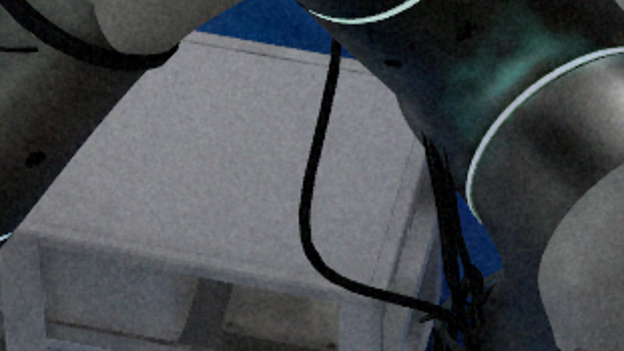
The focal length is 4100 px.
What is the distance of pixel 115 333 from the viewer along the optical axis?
92.79 inches

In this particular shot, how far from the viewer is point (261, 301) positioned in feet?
7.927

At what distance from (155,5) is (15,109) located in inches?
3.03

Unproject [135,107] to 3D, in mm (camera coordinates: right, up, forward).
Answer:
(-101, 39, 2335)

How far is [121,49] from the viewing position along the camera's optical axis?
1732 mm

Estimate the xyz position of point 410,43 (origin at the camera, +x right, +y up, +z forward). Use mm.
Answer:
(46, 62, 1936)

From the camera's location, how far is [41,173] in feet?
5.807

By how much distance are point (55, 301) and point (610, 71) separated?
1.467 ft

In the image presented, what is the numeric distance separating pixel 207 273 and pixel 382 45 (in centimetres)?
35.7

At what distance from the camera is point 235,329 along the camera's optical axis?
2403 millimetres

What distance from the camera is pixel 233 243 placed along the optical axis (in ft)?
7.453

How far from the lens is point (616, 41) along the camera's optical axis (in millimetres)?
2048

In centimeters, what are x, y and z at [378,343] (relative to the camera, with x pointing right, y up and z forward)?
(3.7, -9.4, 227.5)

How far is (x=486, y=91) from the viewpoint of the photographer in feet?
6.625

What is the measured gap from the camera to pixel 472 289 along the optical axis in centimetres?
211.6
